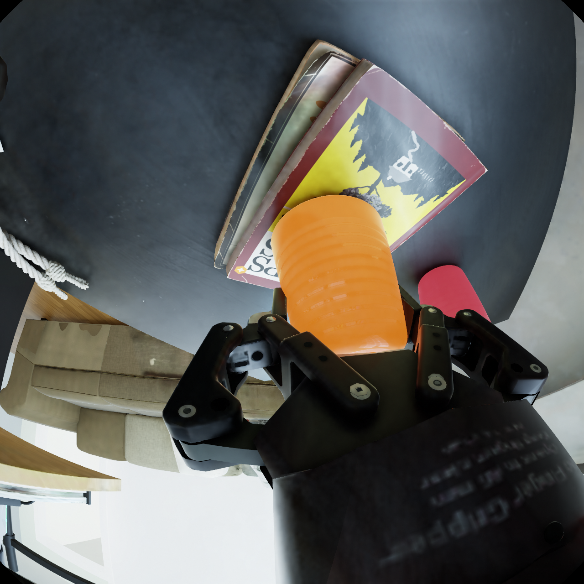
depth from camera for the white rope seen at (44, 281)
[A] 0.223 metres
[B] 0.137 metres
[A] 0.223 metres
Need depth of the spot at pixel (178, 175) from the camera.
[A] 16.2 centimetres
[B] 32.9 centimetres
[A] 16.2 centimetres
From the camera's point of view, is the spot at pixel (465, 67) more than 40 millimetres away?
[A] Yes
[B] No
[A] Yes
